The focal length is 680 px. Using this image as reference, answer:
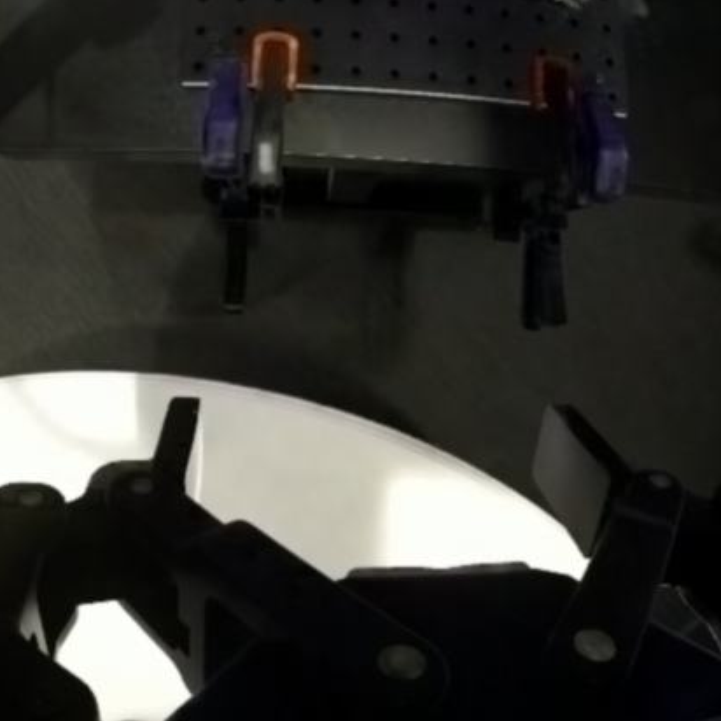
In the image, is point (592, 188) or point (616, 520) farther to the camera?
point (592, 188)

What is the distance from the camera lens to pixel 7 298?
4.584 ft

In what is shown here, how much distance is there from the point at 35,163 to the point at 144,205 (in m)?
0.290

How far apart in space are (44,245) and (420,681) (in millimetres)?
1531

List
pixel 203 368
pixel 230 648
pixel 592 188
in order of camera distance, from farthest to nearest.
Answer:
pixel 203 368 → pixel 592 188 → pixel 230 648

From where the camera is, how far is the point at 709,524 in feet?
0.400

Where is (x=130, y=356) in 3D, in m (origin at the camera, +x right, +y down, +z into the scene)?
(-0.506, -0.006, 1.428)

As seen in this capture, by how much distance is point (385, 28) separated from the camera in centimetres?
40.1

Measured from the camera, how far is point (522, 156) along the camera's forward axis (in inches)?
16.93

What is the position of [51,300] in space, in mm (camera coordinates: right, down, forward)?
(-694, -131, 1405)

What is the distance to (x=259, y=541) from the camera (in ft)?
0.307

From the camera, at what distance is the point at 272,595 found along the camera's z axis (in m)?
0.083

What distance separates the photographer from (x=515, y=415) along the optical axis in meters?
1.495

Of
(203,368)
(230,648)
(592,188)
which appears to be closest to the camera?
(230,648)

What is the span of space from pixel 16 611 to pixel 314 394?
54.55 inches

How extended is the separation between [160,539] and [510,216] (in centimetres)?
43.6

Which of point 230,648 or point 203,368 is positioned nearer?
point 230,648

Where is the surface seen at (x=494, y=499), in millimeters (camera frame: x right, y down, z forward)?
(84, 86, 407)

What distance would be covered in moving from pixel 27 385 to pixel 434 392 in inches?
45.68

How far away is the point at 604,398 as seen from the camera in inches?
59.29

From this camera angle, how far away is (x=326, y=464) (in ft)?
1.302

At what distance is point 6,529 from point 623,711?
0.092 m
